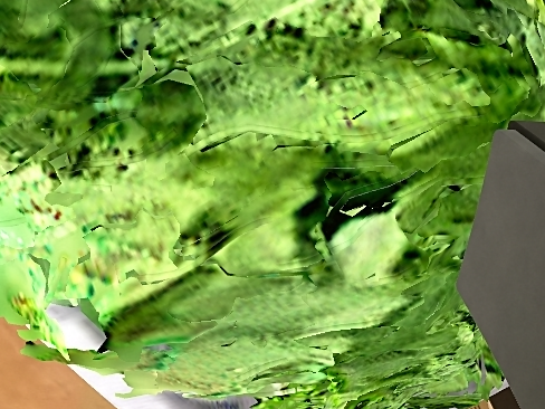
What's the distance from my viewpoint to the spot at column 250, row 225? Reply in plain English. In camera coordinates, the spot at column 250, row 225 has a depth of 11.7 cm.
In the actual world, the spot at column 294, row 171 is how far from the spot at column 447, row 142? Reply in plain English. The vector from the spot at column 294, row 171 to the spot at column 447, row 142 has a length of 3.8 cm.
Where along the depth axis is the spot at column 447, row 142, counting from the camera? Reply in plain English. The depth at the spot at column 447, row 142 is 11.3 cm.
